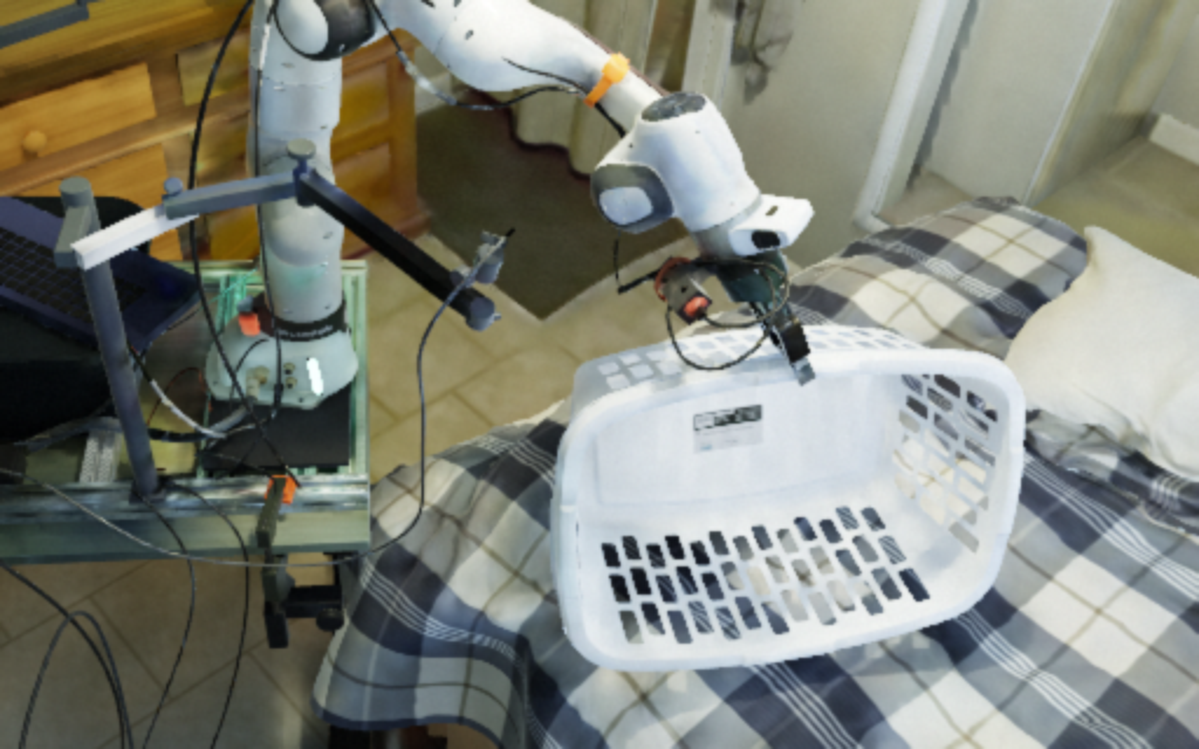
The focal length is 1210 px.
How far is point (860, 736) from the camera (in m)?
1.580
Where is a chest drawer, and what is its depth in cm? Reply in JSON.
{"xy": [90, 104], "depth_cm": 235.8}
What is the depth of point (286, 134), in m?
1.500
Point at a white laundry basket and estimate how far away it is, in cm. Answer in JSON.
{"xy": [694, 469], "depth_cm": 172.0}
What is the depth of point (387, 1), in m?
1.312
